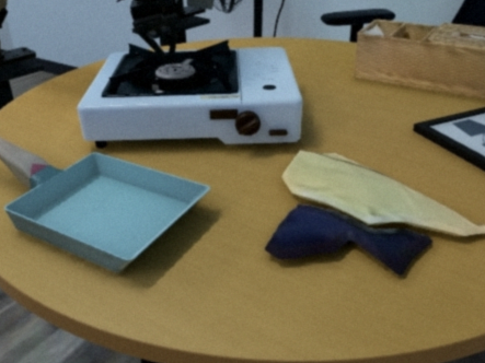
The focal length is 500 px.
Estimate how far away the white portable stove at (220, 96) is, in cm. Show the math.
Physical size ≈ 33.6 cm
Edge pixels: (81, 100), (301, 94)
Size in pixels = √((301 − 81)² + (100 − 94)²) = 220 px
Depth = focal length × physical size ÷ size in pixels = 500 × 33.6 ÷ 220 = 76.4 cm
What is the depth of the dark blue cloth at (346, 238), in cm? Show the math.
Physical size ≈ 16.2 cm
Edge pixels: (277, 229), (423, 249)
Size in pixels = √((423 − 277)² + (249 − 229)²) = 147 px
Depth = focal length × physical size ÷ size in pixels = 500 × 16.2 ÷ 147 = 55.1 cm
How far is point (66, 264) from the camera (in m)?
0.56
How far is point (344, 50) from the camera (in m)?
1.20
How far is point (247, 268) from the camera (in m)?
0.55
